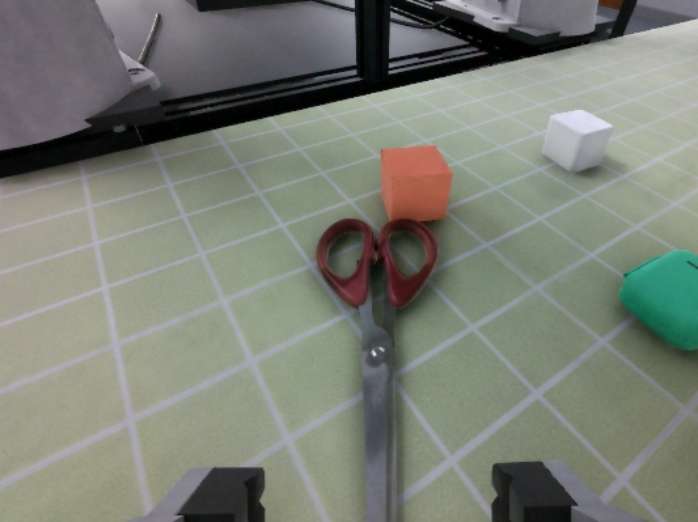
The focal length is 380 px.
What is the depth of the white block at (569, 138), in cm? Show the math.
Physical span ≈ 4.4 cm
Edge pixels: (547, 130), (605, 151)
Span in pixels = √((605 - 547)² + (151 - 130)²) = 62 px
Depth = focal length × physical span / span in pixels = 380 × 4.4 / 62 = 27.0 cm
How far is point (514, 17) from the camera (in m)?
0.495
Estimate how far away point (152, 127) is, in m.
0.381
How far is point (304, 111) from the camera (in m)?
0.339
